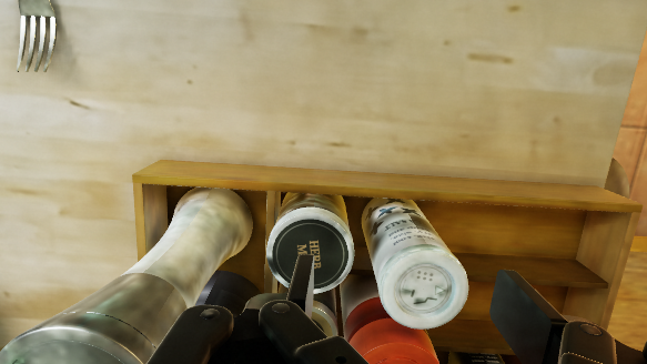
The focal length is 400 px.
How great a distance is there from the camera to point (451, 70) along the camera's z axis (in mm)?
308

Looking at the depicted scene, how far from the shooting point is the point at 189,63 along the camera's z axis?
305mm

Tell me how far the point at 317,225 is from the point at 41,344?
0.14 metres

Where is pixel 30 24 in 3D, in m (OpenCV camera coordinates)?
(-0.215, -0.115, 0.293)

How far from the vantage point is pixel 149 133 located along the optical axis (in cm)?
31.9

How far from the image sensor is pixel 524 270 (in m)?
0.32

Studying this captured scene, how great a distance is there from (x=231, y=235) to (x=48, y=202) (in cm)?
16.8

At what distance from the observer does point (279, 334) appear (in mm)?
101

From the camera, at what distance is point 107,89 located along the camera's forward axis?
0.31 metres

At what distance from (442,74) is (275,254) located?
0.609 feet

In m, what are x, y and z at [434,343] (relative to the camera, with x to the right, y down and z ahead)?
(0.089, 0.129, 0.321)

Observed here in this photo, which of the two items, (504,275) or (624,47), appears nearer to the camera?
(504,275)

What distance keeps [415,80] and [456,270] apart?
0.509ft

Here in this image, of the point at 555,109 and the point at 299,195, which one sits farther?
the point at 555,109

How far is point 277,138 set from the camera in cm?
32.0

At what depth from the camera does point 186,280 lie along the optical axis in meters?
0.21
